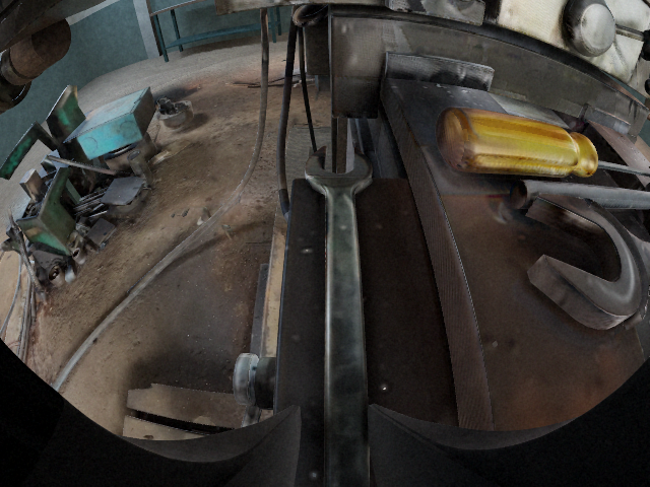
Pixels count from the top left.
**Question:** Does the yellow screwdriver seen at (510, 138) lie on the left-hand or right-hand side of the gripper? Use a full sentence.
**Answer:** To bring the tool in line with the yellow screwdriver seen at (510, 138), nudge it right.

**Question:** Does point (412, 361) lie on the left-hand or right-hand side of the gripper? Use a full sentence.
**Answer:** To bring the tool in line with point (412, 361), nudge it right.

**Question:** Does point (505, 238) lie on the left-hand or right-hand side of the gripper? Use a full sentence.
**Answer:** To bring the tool in line with point (505, 238), nudge it right.

**Question:** Does point (507, 17) lie on the left-hand or right-hand side of the gripper? Use a full sentence.
**Answer:** To bring the tool in line with point (507, 17), nudge it right.

**Question:** In the gripper frame, how far must I translate up or down so I'm aligned with the yellow screwdriver seen at (510, 138) in m? Use a full sentence.
**Answer:** The TCP, moving up or down in the tool frame to center on the yellow screwdriver seen at (510, 138), needs to go 0.104 meters up.

**Question:** How far away from the viewer does the yellow screwdriver seen at (510, 138) sit in m? Use a full sentence.
**Answer:** From where the picture was taken, the yellow screwdriver seen at (510, 138) is about 0.100 meters away.

